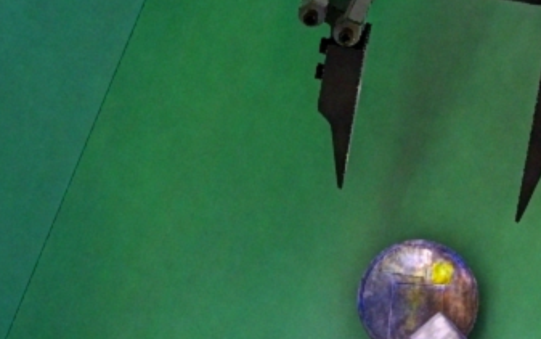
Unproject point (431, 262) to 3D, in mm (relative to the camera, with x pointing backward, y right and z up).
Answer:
(-1404, 56, -33)

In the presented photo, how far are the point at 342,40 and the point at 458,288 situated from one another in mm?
115

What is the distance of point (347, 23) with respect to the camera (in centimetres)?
133.4

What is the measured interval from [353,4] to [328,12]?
2.0 cm

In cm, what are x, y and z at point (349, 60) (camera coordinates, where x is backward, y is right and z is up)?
(-134.3, 2.6, 3.7)

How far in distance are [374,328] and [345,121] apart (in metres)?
0.09

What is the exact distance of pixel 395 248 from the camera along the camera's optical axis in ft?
4.61

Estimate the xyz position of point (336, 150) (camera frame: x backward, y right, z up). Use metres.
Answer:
(-1.364, 0.022, 0.007)

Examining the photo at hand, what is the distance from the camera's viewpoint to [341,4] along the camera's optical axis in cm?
134.3

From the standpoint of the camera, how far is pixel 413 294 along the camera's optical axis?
140.4 centimetres

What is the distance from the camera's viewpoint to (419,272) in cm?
140.2

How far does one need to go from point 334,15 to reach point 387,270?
0.11 meters

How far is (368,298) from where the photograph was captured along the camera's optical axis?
140.2cm

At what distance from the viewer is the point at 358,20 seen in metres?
1.32

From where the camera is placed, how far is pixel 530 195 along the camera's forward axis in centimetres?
136.3

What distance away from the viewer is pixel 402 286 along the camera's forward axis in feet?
4.61

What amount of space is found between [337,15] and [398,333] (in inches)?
4.98
